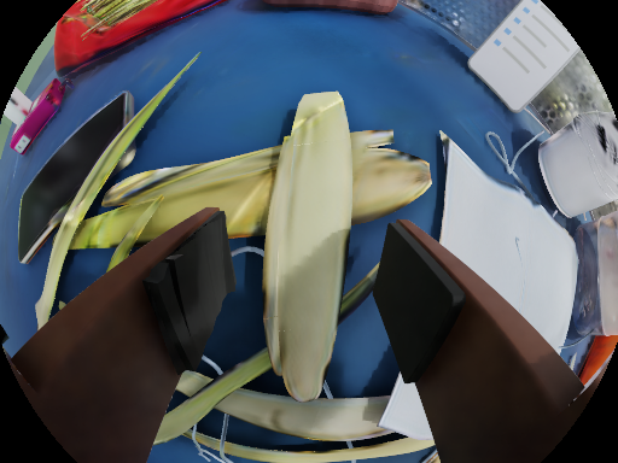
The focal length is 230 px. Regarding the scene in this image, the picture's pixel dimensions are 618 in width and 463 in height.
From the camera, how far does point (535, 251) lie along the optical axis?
0.10 m

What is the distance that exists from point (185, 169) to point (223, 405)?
0.11 meters

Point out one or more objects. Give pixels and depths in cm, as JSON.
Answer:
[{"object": "palm leaf", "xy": [292, 312], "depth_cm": 7.2}, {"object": "white thread spool", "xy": [561, 193], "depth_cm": 9.8}]

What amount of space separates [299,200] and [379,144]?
0.06 m

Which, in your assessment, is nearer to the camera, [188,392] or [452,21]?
[188,392]

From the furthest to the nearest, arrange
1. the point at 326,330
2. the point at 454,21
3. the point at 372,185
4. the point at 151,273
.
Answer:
the point at 454,21
the point at 372,185
the point at 326,330
the point at 151,273

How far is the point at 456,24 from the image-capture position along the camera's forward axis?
0.14m

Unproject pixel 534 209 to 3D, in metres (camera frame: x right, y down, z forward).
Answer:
(0.160, -0.016, 0.103)

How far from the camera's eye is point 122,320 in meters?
0.02

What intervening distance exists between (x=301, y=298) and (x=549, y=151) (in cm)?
22.6

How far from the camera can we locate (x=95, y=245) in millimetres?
84

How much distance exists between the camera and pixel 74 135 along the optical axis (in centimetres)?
10.0

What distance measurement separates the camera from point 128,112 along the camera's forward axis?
0.10 m

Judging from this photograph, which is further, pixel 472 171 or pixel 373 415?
pixel 472 171

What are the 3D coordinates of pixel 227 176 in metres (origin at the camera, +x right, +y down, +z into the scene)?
(-0.037, -0.025, 0.097)

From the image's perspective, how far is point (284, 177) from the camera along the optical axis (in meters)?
0.09

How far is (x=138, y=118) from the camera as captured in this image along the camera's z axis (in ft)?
0.31

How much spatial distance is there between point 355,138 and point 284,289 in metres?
0.08
